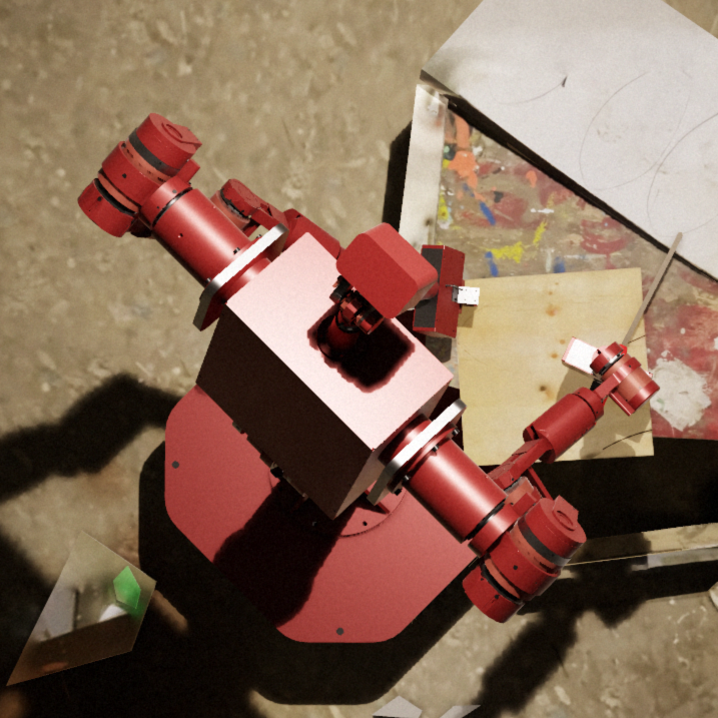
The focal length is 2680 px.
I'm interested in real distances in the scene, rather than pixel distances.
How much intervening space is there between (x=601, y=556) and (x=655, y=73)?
848 millimetres

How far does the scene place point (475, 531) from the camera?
3651 millimetres

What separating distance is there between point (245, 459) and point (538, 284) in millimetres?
625

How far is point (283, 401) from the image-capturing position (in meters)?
3.696

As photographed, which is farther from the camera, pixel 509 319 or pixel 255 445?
pixel 509 319

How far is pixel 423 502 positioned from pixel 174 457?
1.119 m

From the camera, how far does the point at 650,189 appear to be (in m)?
4.453

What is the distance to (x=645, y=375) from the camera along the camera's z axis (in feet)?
13.485

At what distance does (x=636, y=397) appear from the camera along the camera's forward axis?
4.095m

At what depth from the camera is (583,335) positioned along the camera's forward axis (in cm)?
445.2

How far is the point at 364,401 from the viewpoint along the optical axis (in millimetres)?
3608

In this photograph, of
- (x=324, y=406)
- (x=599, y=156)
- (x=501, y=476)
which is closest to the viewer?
(x=324, y=406)

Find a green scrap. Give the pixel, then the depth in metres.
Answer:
[129,593], 4.911 metres

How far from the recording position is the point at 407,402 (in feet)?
11.876

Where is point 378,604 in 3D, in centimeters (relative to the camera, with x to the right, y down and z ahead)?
(3.3, 42.6, 465.2)

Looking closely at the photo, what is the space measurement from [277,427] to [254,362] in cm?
13.5

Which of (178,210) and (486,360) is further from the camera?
(486,360)

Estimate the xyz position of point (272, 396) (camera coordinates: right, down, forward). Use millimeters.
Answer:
(-119, 51, 3714)
